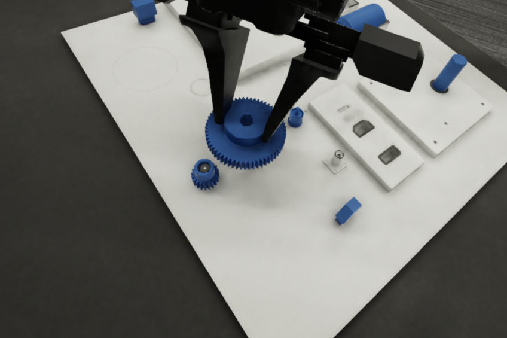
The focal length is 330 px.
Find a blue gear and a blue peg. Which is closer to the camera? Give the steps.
Blue gear: pixel (213, 175), depth ≈ 27.3 cm
Blue peg: pixel (442, 81), depth ≈ 36.1 cm
Depths: 27.3 < 36.1
Closer: blue gear
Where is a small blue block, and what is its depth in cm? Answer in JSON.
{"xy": [340, 217], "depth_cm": 26.6}
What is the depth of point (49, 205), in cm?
25.7
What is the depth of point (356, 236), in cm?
27.4
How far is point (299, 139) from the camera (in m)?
0.319
